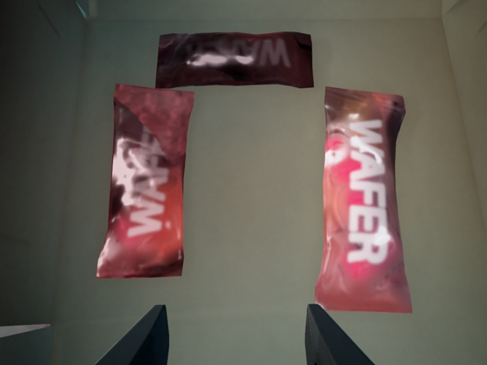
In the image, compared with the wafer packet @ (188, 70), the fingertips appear lower.
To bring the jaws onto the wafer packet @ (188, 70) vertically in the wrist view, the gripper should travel 4.5 centimeters up.
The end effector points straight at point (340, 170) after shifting 4.5 centimeters to the right and 0.9 centimeters up.
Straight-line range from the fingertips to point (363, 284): 7.8 centimeters.
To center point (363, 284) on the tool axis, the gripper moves 5.1 centimeters to the right and 2.9 centimeters down.
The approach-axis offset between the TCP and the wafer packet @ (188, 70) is 11.7 centimeters.
